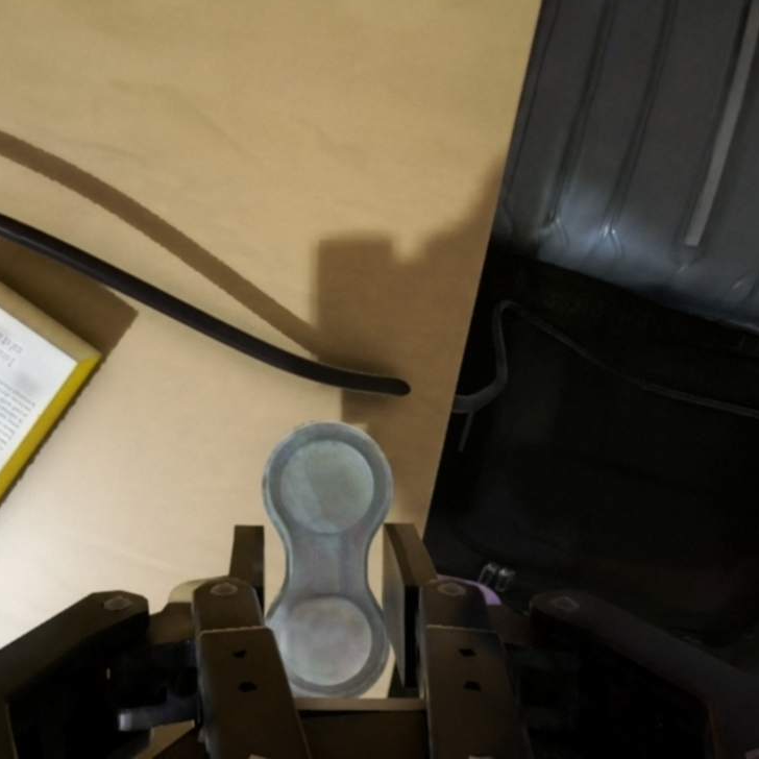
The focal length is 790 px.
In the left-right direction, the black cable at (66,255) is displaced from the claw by 2.8 inches to the left.
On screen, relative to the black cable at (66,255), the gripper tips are lower.
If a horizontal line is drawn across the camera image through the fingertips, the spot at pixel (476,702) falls below it.
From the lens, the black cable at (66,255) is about 8.7 inches away.
